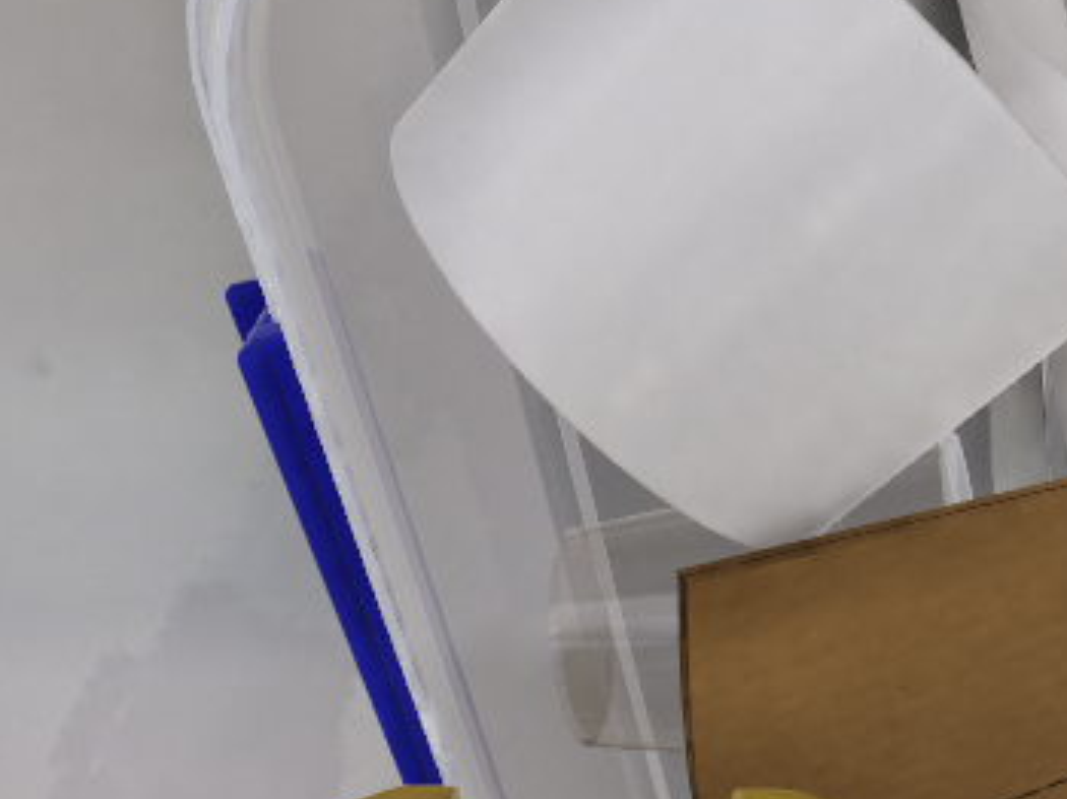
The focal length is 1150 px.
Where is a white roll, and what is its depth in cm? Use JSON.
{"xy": [681, 300], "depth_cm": 9.4}
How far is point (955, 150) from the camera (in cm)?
8.6
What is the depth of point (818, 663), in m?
0.117
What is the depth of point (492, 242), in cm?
10.0
